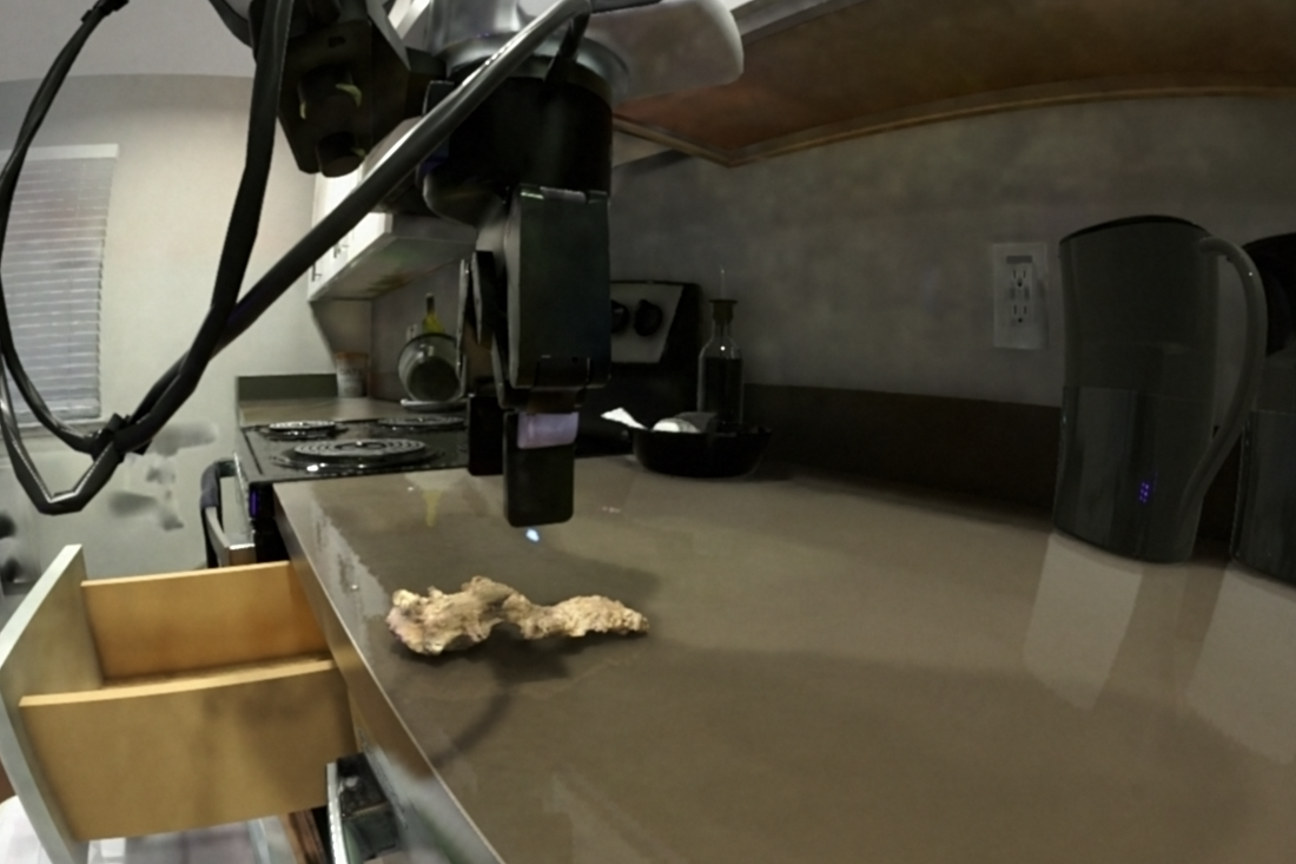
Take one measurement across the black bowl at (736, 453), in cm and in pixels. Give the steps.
Actual size ≈ 14.9 cm
Edges: (632, 448), (764, 450)
Size in the image = √((764 − 632)² + (450 − 448)²) = 132 px
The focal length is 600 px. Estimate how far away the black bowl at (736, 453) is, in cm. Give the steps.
Depth = focal length × actual size ÷ size in the image = 600 × 14.9 ÷ 132 = 67.7 cm
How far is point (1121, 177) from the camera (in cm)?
40.0
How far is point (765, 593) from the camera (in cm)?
30.5
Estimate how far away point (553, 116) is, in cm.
18.4
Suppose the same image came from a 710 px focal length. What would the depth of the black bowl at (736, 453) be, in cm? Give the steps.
Depth = focal length × actual size ÷ size in the image = 710 × 14.9 ÷ 132 = 80.1 cm
